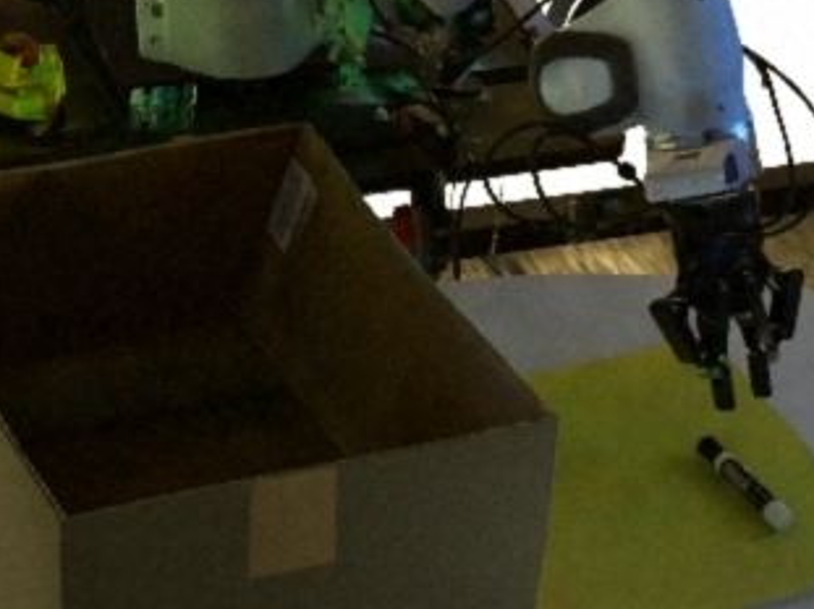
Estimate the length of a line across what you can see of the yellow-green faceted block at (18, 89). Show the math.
Real size ≈ 9.3 cm
Edge pixels: (18, 33), (18, 135)
Size in pixels = 135 − 33 = 102 px
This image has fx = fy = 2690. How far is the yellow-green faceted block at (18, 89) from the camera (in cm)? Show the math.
Distance from the camera = focal length × real size / size in pixels = 2690 × 9.3 / 102 = 245.3 cm
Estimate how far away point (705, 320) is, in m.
2.166
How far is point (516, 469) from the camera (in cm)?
183.6
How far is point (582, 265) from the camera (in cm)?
390.2
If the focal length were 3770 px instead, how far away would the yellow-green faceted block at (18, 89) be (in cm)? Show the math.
Distance from the camera = focal length × real size / size in pixels = 3770 × 9.3 / 102 = 343.7 cm
